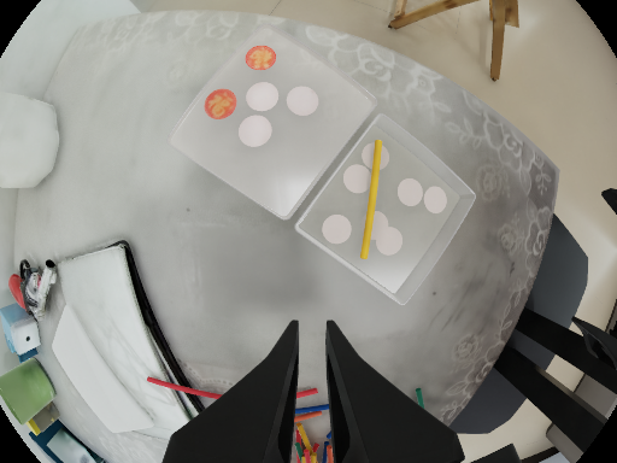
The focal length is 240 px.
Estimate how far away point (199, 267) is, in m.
0.16
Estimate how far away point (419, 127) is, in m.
0.15
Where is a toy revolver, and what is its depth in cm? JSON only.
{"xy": [39, 288], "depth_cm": 14.2}
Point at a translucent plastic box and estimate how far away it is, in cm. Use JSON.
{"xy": [238, 123], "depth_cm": 12.7}
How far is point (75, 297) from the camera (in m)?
0.15
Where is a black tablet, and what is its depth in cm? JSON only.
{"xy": [170, 358], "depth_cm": 15.8}
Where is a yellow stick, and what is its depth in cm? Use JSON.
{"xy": [365, 248], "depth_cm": 14.5}
